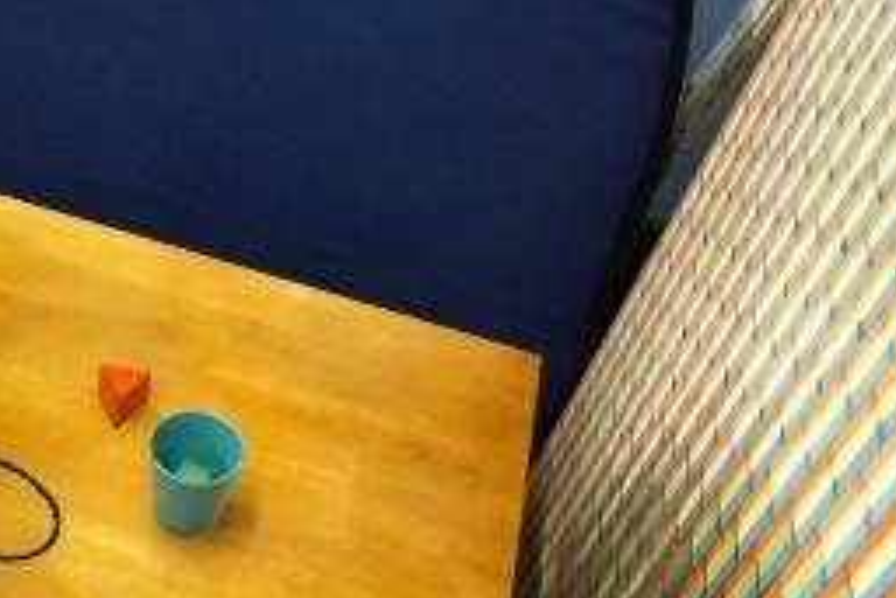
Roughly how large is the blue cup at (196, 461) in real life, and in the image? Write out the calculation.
True size ≈ 10.5 cm
Edge pixels: (196, 409), (196, 538)
Size in pixels = 538 - 409 = 129 px
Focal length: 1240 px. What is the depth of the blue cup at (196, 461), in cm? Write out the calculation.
Distance from the camera = focal length * true size / size in pixels = 1240 * 10.5 / 129 = 100.9 cm
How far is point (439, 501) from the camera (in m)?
1.105
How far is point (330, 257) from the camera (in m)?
1.472
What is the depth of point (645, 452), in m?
1.025
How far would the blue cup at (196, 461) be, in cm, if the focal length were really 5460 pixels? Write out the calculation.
Distance from the camera = focal length * true size / size in pixels = 5460 * 10.5 / 129 = 444.4 cm
